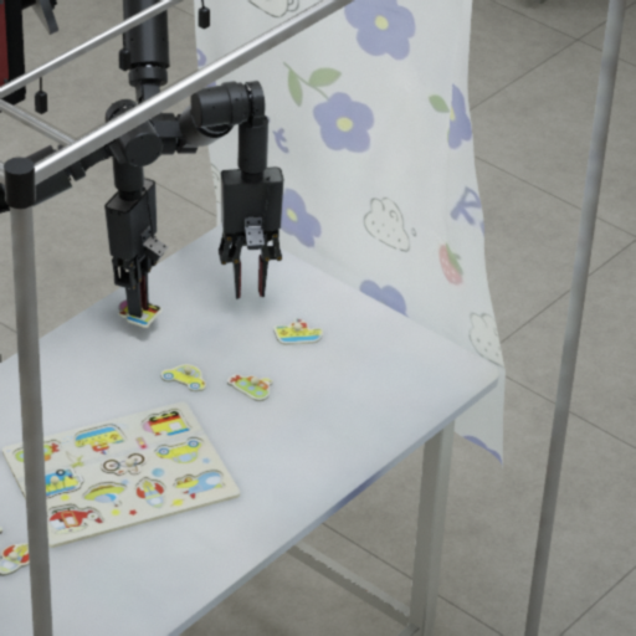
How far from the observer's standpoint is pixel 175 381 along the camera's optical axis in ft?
12.019

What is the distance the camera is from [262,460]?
3.527m

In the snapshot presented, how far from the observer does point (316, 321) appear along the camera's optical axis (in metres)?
3.797

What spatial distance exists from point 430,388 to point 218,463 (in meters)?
0.386

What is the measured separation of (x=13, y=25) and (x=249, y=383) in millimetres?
680

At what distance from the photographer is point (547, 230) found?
527.5 cm

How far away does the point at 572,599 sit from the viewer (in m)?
4.358

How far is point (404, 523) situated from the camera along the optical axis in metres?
4.502

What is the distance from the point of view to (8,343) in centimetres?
488.5

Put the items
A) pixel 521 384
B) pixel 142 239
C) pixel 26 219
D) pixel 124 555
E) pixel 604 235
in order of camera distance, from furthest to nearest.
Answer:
pixel 604 235
pixel 521 384
pixel 142 239
pixel 124 555
pixel 26 219

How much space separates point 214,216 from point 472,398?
5.620 ft

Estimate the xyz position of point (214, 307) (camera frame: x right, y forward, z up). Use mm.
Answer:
(-171, 3815, 17)

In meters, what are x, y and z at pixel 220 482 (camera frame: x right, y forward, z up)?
(-0.146, 3.479, -0.247)

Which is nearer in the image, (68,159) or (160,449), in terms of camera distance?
(68,159)

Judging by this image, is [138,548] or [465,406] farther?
[465,406]

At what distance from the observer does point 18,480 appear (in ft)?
11.358

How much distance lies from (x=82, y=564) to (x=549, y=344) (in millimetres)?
1840
